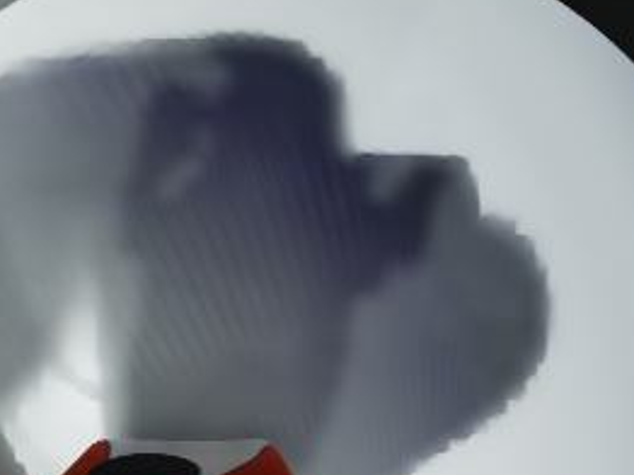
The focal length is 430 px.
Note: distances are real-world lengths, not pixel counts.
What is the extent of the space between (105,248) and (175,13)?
132mm

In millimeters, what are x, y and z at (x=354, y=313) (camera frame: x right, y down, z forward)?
(18, 35, 200)

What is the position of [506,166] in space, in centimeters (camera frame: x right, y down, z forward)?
(11.1, -4.2, 23.3)

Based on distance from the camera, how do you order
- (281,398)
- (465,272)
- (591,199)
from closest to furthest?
(281,398), (465,272), (591,199)

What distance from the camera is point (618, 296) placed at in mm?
245

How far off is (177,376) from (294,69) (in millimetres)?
161

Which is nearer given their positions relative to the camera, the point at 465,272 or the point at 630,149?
the point at 465,272

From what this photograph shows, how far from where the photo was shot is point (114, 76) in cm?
19.1

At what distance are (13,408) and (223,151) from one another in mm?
162

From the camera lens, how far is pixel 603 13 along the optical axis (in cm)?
69.0

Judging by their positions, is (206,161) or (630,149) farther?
(630,149)

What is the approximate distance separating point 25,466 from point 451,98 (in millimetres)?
298

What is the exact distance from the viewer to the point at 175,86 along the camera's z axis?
0.197 metres

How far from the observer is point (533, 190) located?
0.236 metres

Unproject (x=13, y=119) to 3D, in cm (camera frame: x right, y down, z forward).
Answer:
(-15.0, -6.5, 17.6)

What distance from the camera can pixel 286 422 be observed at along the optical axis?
186 mm

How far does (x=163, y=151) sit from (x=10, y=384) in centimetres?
13.6

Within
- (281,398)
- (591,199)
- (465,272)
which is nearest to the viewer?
(281,398)

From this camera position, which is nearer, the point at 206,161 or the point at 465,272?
the point at 206,161

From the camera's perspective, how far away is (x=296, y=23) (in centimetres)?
21.7

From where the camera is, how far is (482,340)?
0.705 ft

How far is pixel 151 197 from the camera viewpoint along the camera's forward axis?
0.187 metres

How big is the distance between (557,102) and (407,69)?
0.114 m
